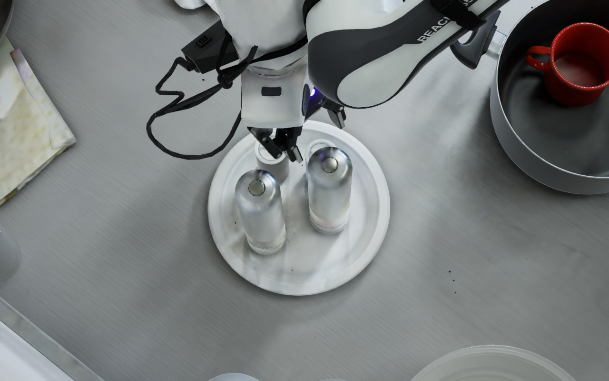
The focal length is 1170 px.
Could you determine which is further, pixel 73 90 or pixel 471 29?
pixel 73 90

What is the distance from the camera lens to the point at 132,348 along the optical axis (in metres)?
1.451

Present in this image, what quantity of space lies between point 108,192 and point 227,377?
1.101 feet

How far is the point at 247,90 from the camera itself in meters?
1.200

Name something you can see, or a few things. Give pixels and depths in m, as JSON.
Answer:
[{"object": "red cup", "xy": [574, 56], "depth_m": 1.541}]

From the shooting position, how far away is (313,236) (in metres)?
1.483

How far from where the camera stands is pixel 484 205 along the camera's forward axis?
149.3cm

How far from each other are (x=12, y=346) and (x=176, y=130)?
54.1cm

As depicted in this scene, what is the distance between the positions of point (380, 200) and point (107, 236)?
13.79 inches

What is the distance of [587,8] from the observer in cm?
149.6

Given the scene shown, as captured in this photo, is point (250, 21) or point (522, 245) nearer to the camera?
point (250, 21)

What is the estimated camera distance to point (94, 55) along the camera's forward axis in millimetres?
1559

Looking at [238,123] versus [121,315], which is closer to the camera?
[238,123]

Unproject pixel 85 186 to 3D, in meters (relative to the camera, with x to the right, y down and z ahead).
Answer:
(-0.281, -0.005, 1.509)

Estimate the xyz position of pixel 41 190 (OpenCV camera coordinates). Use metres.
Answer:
(-0.338, 0.000, 1.509)

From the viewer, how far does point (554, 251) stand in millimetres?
1475

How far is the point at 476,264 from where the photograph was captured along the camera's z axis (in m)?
1.472

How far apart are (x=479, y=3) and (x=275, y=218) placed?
404mm
